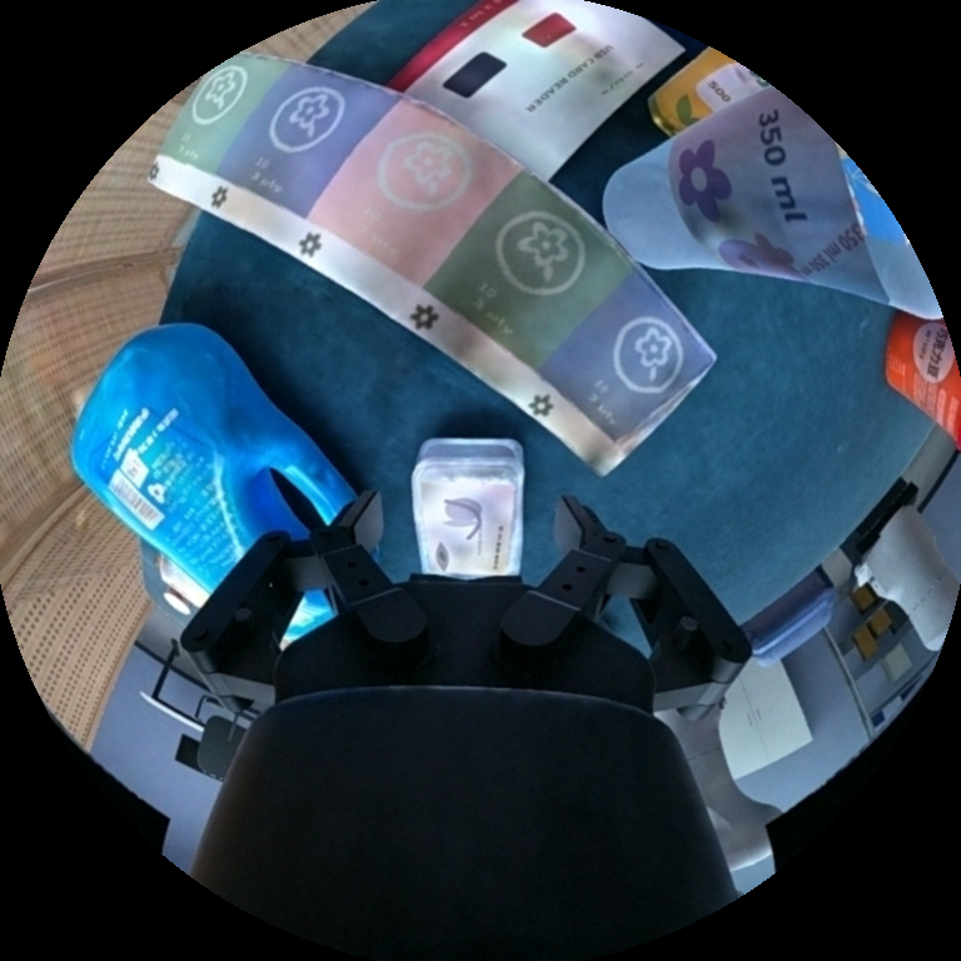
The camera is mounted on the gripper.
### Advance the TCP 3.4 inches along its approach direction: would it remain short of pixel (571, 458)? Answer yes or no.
no

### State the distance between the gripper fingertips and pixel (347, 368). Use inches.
about 4 inches

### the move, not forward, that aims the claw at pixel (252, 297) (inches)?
left 5 inches and up 4 inches

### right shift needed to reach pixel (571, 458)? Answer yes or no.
yes

